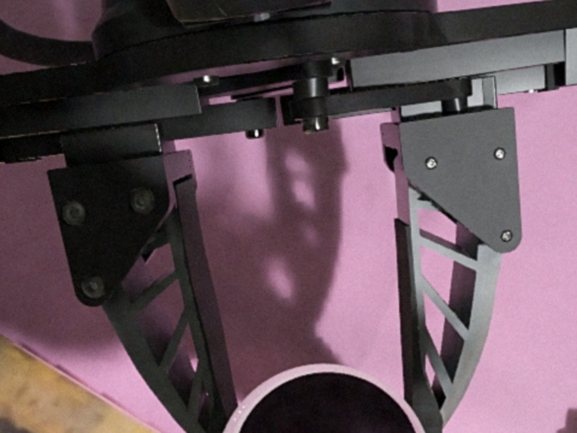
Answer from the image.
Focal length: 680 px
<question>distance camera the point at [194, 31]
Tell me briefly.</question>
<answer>Along the camera's viewing axis, the point at [194, 31] is 12.8 cm out.</answer>
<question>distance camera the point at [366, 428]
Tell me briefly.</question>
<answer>Along the camera's viewing axis, the point at [366, 428] is 13.7 cm out.</answer>
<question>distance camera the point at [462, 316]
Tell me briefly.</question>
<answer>Along the camera's viewing axis, the point at [462, 316] is 16.6 cm out.</answer>
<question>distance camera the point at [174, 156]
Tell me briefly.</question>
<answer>Along the camera's viewing axis, the point at [174, 156] is 16.2 cm out.</answer>
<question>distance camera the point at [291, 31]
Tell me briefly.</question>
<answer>Along the camera's viewing axis, the point at [291, 31] is 12.5 cm out.</answer>
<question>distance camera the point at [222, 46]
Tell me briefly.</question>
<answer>Along the camera's viewing axis, the point at [222, 46] is 12.6 cm out.</answer>
